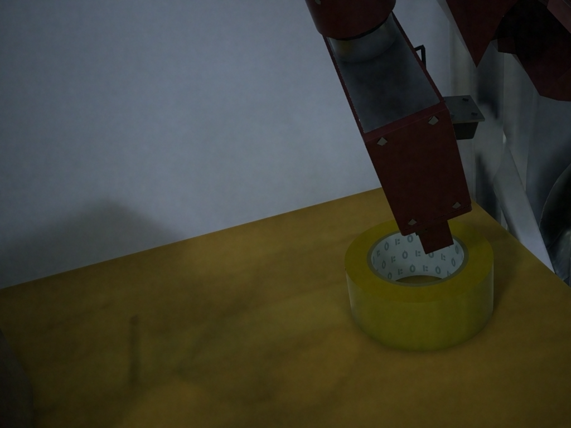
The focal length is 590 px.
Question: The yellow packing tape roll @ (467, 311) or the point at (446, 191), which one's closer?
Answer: The point at (446, 191) is closest.

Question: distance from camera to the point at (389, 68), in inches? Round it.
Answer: Its depth is about 13 inches.

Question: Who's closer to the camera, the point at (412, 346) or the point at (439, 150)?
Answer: The point at (439, 150), by the look of it.

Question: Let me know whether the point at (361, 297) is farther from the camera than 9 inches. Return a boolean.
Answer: True

